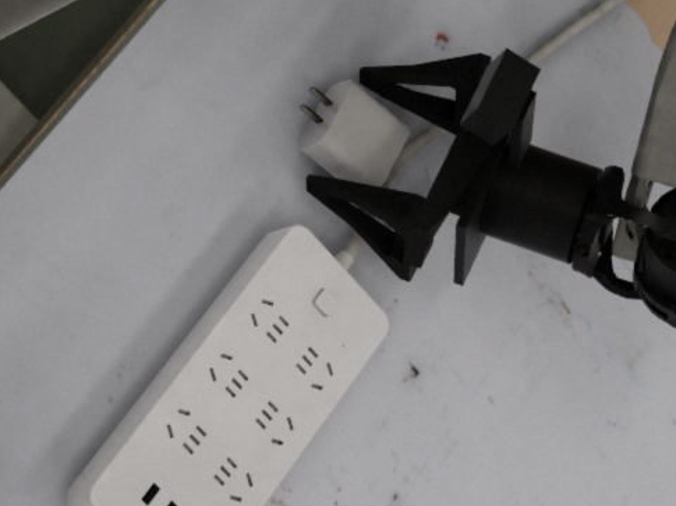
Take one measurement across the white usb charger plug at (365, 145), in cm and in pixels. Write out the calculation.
Physical size ≈ 5.6 cm
Edges: (318, 107), (391, 167)
Size in the image = √((391 - 318)² + (167 - 107)²) = 94 px
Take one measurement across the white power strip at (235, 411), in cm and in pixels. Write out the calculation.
Physical size ≈ 8.9 cm
Edges: (168, 360), (296, 458)
Size in the image = √((296 - 168)² + (458 - 360)²) = 161 px
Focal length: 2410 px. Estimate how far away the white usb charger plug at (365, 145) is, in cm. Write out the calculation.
Depth = focal length · physical size / size in the image = 2410 · 5.6 / 94 = 143.6 cm
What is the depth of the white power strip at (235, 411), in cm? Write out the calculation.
Depth = focal length · physical size / size in the image = 2410 · 8.9 / 161 = 133.2 cm
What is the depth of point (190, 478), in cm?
128.8
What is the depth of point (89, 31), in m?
2.12
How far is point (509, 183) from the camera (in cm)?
134.2
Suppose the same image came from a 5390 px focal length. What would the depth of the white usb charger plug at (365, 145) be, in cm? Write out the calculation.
Depth = focal length · physical size / size in the image = 5390 · 5.6 / 94 = 321.1 cm
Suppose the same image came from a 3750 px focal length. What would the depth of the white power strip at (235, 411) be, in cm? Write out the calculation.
Depth = focal length · physical size / size in the image = 3750 · 8.9 / 161 = 207.3 cm
